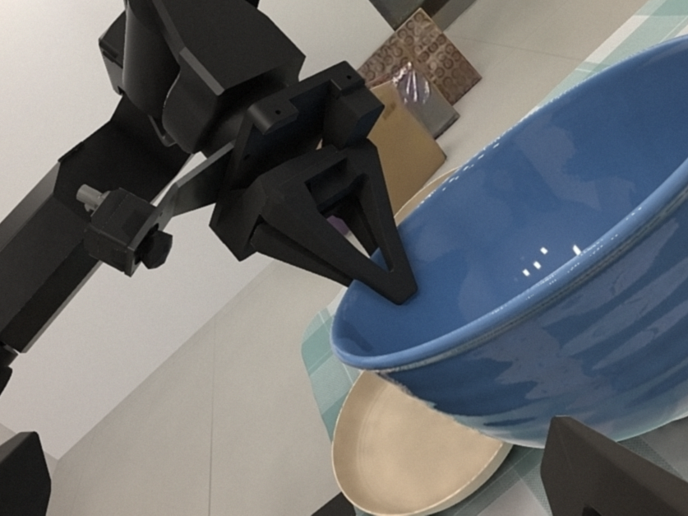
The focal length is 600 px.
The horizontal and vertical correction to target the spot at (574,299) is seven centimetres to the right and zero centimetres up.
